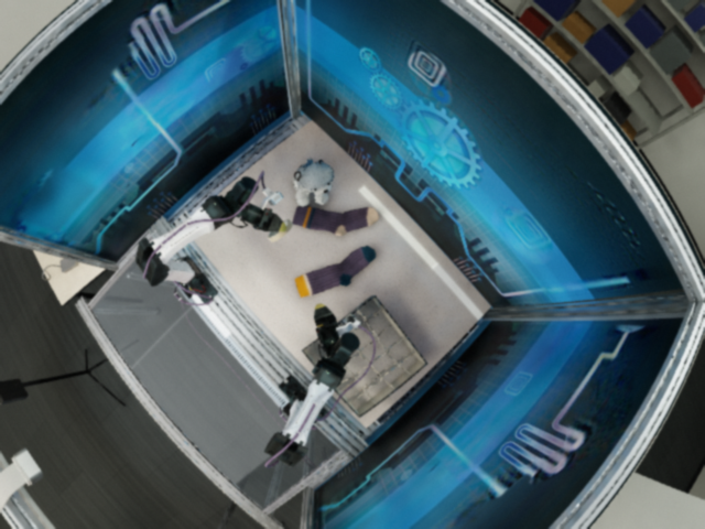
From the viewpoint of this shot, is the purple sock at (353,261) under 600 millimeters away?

No.

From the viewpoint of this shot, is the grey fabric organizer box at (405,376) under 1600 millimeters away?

Yes.

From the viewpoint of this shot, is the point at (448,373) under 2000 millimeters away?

Yes.

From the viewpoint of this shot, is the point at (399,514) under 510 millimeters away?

No.

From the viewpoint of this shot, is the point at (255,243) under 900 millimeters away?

No.

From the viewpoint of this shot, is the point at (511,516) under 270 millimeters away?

No.

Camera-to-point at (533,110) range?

Its depth is about 532 millimeters.

